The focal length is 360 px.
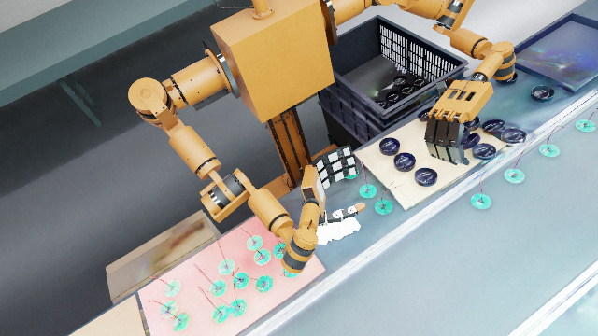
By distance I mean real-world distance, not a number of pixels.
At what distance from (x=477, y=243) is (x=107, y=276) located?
144.5 cm

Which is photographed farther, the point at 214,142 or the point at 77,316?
the point at 214,142

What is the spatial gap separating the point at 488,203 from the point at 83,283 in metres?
2.317

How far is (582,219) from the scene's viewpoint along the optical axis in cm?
105.6

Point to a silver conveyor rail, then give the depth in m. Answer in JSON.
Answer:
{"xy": [332, 281], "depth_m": 1.106}

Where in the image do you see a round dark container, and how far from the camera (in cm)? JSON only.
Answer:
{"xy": [517, 138], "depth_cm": 127.4}

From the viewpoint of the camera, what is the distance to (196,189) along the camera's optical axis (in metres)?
2.541

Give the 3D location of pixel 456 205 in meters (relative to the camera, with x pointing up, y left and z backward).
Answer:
(-0.123, -0.511, -1.173)

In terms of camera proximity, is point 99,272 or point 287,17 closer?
point 287,17

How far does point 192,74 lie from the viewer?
3.382 ft

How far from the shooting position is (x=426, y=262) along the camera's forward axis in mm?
1079

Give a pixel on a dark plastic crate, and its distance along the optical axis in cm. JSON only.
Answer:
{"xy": [363, 112], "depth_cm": 160.4}

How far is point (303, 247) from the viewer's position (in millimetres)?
892

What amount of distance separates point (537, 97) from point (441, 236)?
0.682 metres

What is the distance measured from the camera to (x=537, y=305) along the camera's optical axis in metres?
0.944

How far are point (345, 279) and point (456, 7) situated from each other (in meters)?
1.016

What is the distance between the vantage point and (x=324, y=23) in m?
1.132

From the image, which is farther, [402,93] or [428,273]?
[402,93]

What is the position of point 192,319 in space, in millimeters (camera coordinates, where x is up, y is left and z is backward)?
(-470, 331, -1120)

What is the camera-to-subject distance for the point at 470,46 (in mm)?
1207
